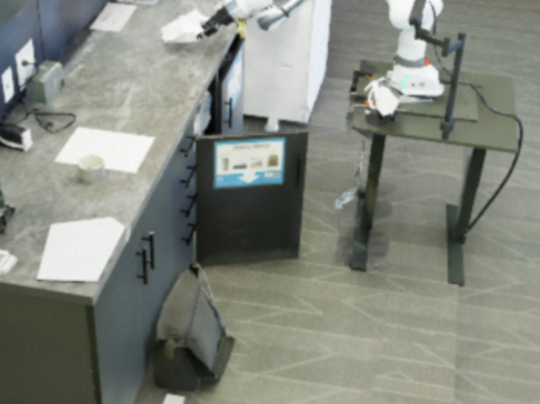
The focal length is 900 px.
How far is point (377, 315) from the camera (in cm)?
375.3
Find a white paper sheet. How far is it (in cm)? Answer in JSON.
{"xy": [80, 142], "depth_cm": 315.4}
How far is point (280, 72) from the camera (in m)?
4.751
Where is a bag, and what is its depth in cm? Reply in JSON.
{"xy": [183, 354], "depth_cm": 330.8}
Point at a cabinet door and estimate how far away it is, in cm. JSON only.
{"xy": [234, 172], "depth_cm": 367.3}
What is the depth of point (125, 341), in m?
2.965
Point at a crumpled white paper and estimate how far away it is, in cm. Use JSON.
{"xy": [171, 34], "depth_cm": 374.5}
